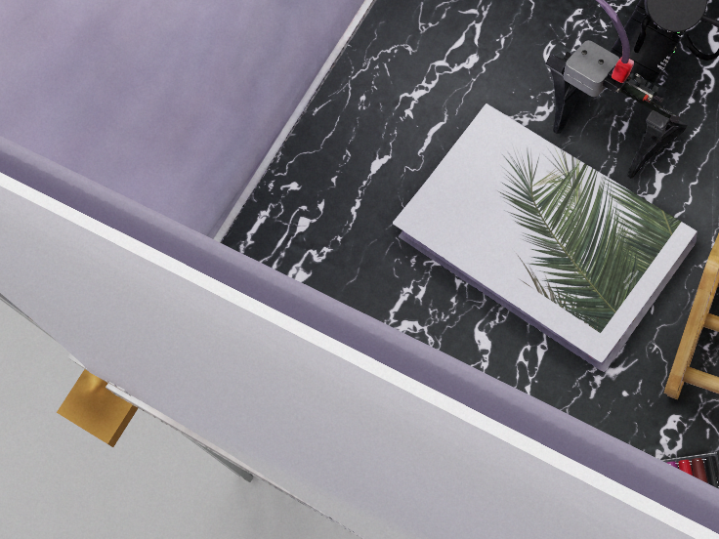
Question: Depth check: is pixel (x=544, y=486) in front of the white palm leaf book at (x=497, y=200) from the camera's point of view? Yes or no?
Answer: Yes

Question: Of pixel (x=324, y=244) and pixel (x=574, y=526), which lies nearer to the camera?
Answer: pixel (x=574, y=526)

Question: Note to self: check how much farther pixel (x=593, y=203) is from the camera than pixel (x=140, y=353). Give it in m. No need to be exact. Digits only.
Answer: 0.4

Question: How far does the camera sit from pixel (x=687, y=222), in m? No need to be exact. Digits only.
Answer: 1.5

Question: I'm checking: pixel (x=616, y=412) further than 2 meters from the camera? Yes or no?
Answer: No

